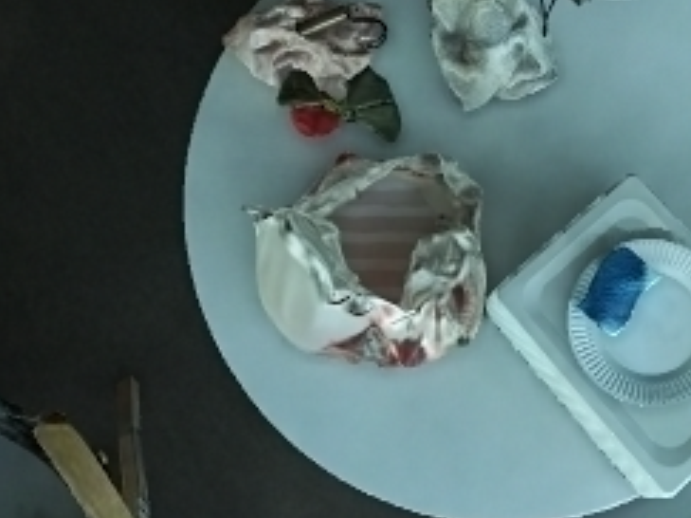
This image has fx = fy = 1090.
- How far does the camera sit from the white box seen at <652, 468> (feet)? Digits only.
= 4.7
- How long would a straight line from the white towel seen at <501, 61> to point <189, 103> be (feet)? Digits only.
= 3.6
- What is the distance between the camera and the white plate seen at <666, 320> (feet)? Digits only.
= 4.8
